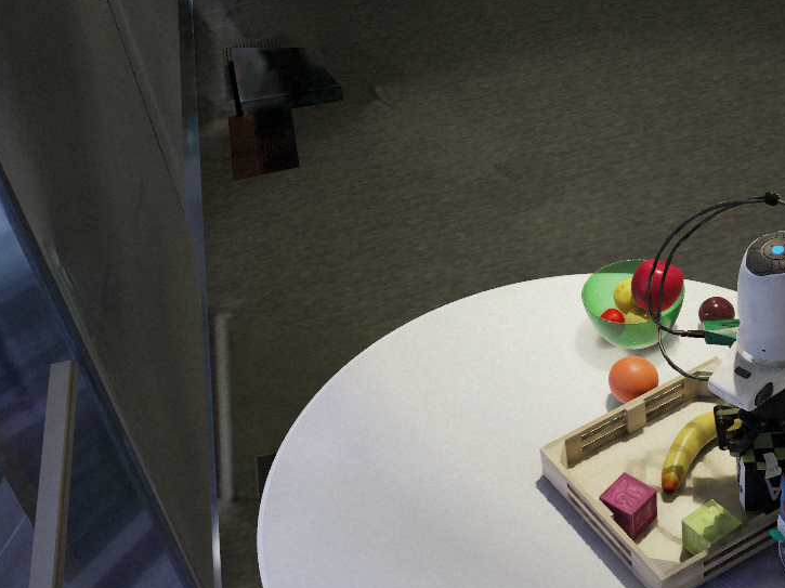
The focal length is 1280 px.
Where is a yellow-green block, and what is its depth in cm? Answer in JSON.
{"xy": [701, 528], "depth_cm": 161.6}
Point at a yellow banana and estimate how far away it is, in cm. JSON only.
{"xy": [685, 440], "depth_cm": 174.2}
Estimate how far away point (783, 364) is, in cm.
149.7
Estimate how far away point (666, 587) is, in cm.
158.2
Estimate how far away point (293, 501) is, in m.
1.846
